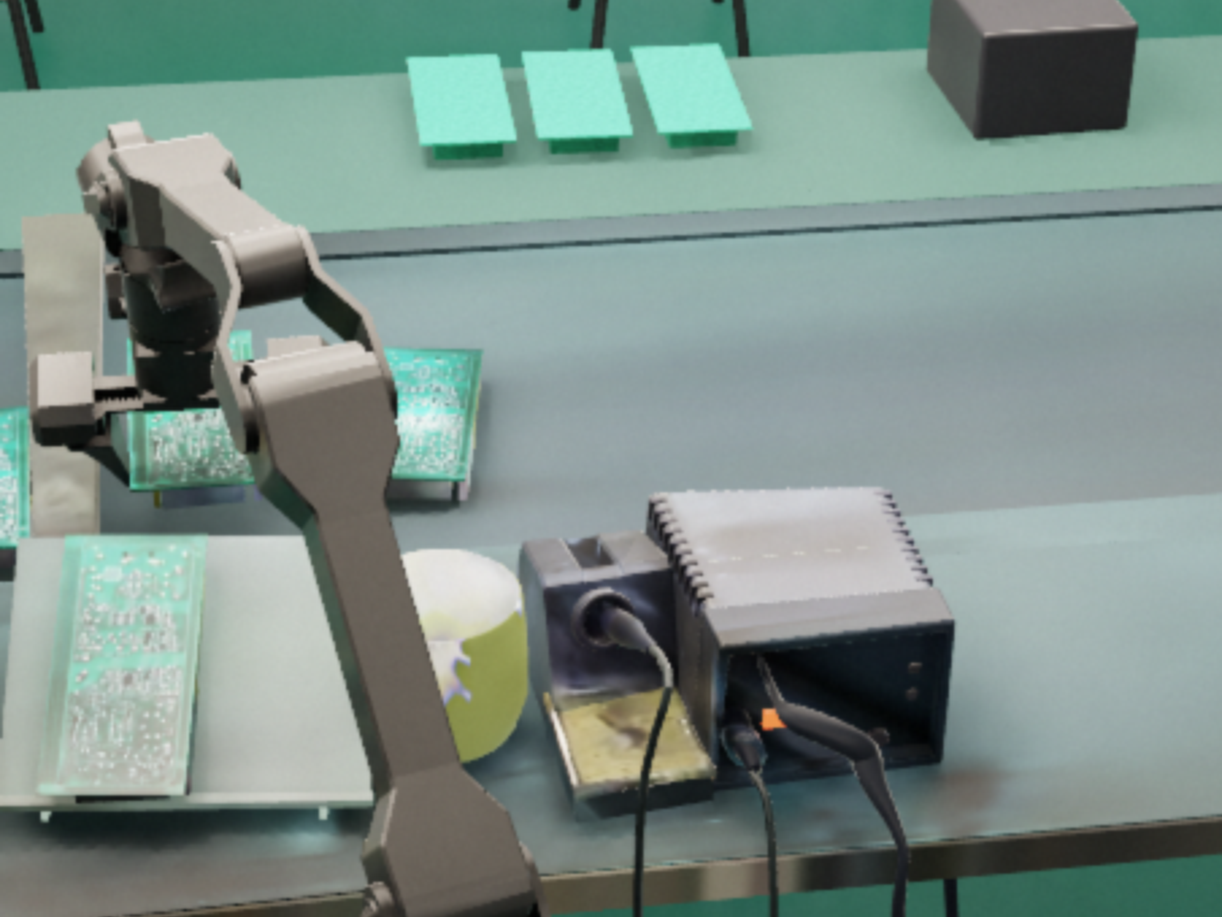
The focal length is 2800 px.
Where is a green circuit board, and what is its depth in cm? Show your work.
Pixel: (114, 645)
Edges: (51, 661), (197, 674)
Size in pixels = √((197 − 51)² + (674 − 661)²) = 147 px
Actual size ≈ 8.5 cm
Distance = focal length × actual size / size in pixels = 2800 × 8.5 / 147 = 161.9 cm
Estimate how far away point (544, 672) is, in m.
1.69
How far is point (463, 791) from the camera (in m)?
1.40
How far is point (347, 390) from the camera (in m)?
1.43
